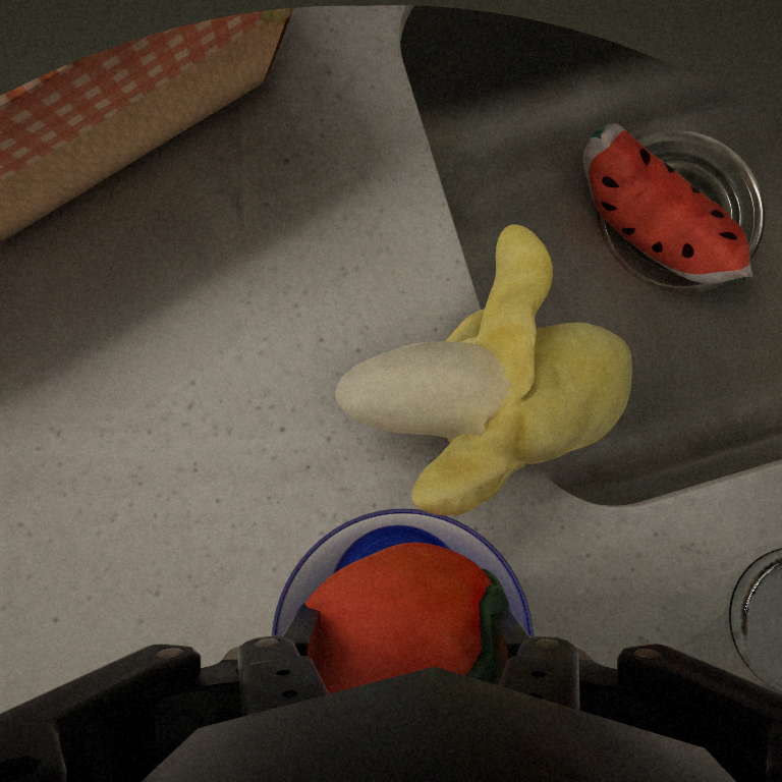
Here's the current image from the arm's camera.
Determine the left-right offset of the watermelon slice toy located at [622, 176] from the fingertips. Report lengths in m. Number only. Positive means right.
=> 0.145
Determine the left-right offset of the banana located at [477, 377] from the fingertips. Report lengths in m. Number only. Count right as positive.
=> 0.025
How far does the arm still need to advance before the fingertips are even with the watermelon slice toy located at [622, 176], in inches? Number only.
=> 8.1
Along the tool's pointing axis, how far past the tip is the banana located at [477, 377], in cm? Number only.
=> 2.9
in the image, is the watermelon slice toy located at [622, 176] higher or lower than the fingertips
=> higher
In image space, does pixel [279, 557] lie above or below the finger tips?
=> above
